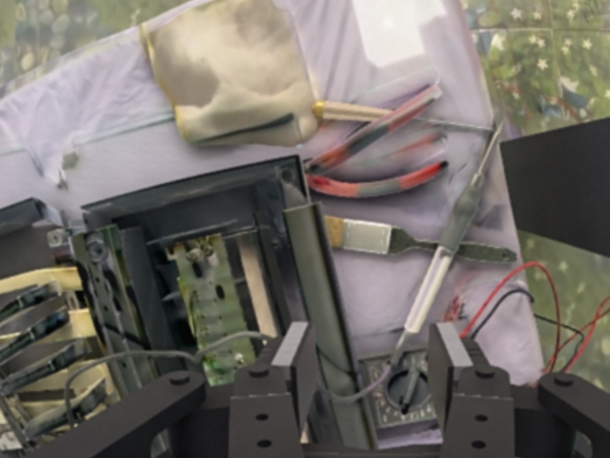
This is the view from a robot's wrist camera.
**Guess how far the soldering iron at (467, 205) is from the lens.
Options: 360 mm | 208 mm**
360 mm

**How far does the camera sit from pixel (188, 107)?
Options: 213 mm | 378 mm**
378 mm

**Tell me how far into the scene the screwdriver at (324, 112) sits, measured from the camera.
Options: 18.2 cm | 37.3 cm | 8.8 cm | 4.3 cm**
37.3 cm

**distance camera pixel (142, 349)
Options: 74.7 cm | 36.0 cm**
36.0 cm

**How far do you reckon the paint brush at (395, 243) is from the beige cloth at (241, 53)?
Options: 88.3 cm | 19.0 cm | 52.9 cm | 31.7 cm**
19.0 cm

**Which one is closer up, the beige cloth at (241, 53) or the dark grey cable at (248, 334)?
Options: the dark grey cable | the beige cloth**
the dark grey cable

